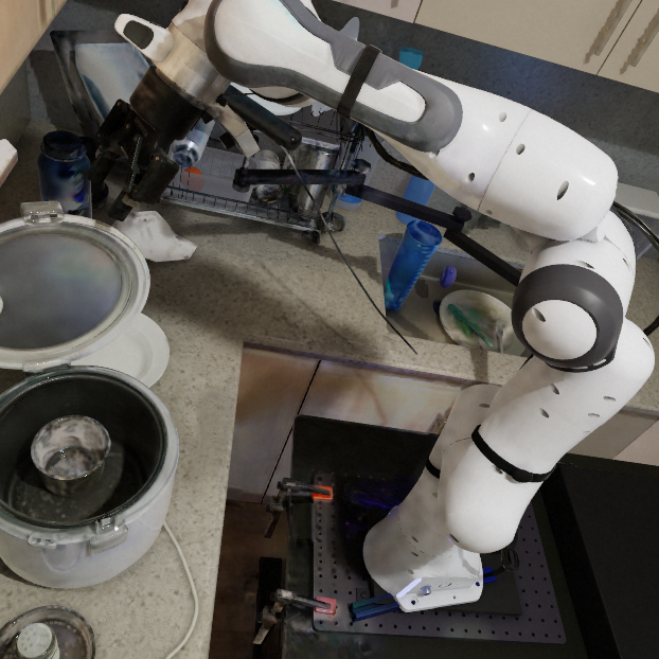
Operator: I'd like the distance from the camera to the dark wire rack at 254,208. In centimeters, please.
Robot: Approx. 156.4 centimetres
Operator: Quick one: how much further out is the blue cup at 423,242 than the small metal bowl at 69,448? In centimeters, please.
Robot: Approx. 62.6 centimetres
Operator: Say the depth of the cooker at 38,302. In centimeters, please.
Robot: Approx. 83.2 centimetres
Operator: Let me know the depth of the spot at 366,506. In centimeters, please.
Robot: Approx. 118.6 centimetres
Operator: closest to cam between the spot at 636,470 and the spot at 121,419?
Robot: The spot at 121,419
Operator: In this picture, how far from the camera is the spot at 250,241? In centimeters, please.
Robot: Approx. 153.6 centimetres
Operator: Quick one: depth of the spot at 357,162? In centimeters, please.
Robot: Approx. 112.0 centimetres
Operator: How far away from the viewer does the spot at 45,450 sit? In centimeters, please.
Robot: Approx. 93.7 centimetres
